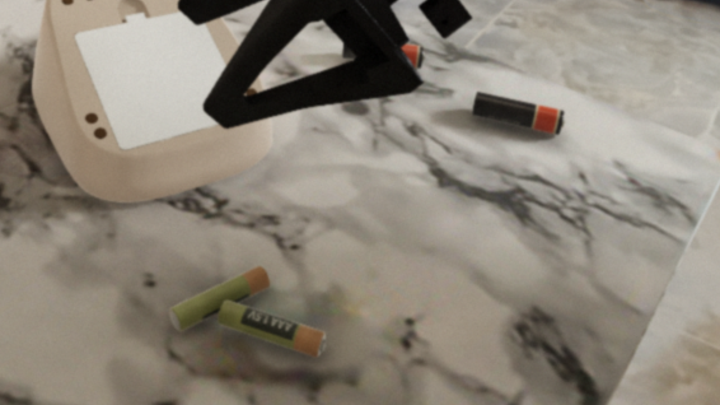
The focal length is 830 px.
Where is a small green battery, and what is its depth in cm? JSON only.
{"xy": [283, 326], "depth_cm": 32.6}
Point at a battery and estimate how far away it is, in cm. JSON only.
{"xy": [524, 115], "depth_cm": 45.8}
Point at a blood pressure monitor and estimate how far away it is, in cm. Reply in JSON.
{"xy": [56, 94], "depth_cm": 40.6}
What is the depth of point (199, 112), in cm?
40.7
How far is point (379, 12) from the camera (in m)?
0.29
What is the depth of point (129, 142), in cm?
38.7
